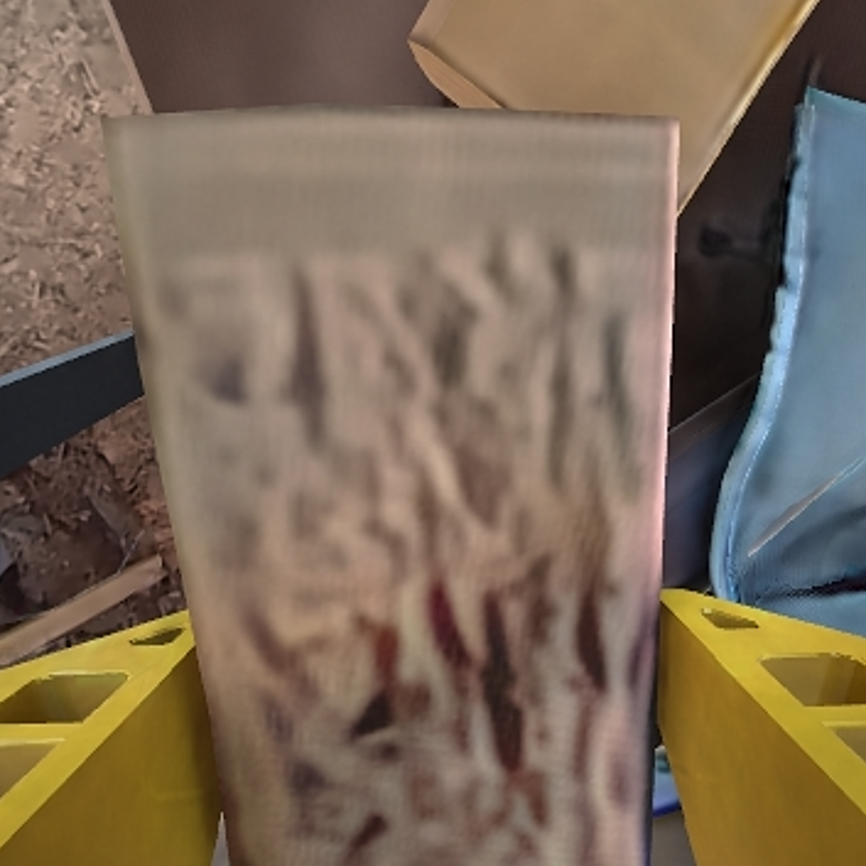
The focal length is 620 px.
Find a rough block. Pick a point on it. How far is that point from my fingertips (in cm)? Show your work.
Where the fingertips would meet: at (440, 624), depth ≈ 9.3 cm
Rough block: at (410, 646), depth ≈ 7.5 cm
Forward = object depth - fingertip depth = 7.5 - 9.3 = -1.8 cm
Right of the fingertips ≈ -0.4 cm
Down from the fingertips ≈ -0.4 cm
Straight-line distance = √(forward² + right² + down²) = √((-1.8)² + (-0.4)² + (-0.4)²) = 1.9 cm
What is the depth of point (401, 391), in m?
0.065
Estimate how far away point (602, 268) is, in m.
0.066
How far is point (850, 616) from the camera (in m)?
0.156
